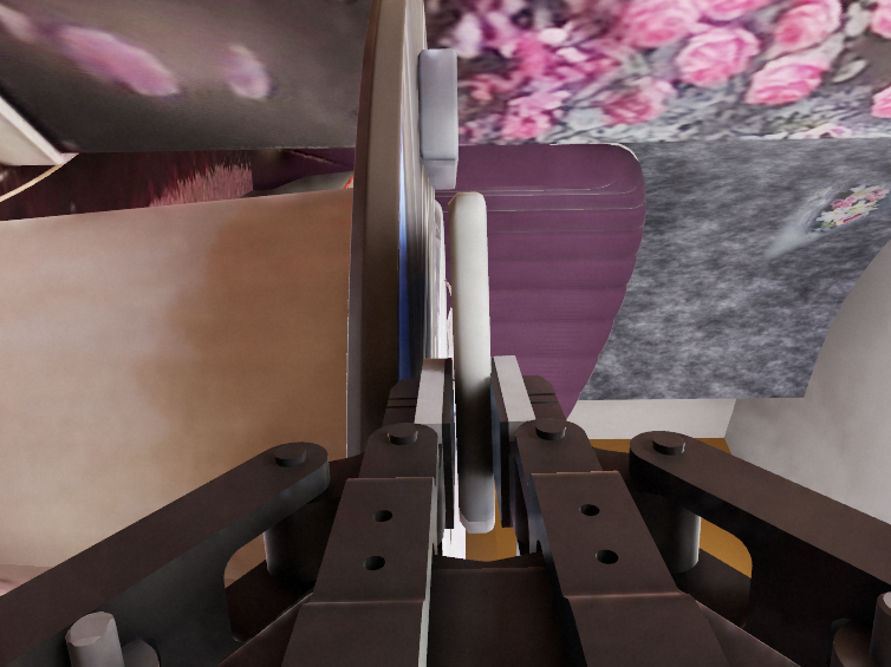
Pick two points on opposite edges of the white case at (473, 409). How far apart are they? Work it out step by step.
True span ≈ 7.4 cm
Endpoints: (466, 192), (477, 533)
Apparent span = √((477 - 466)² + (533 - 192)²) = 341 px
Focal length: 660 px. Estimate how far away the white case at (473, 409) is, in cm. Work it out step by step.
Depth = focal length × true span / apparent span = 660 × 7.4 / 341 = 14.3 cm
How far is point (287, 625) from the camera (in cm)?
7.4
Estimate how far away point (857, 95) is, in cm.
68.4
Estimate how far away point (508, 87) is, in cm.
66.8
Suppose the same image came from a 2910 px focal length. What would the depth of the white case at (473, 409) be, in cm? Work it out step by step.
Depth = focal length × true span / apparent span = 2910 × 7.4 / 341 = 63.1 cm
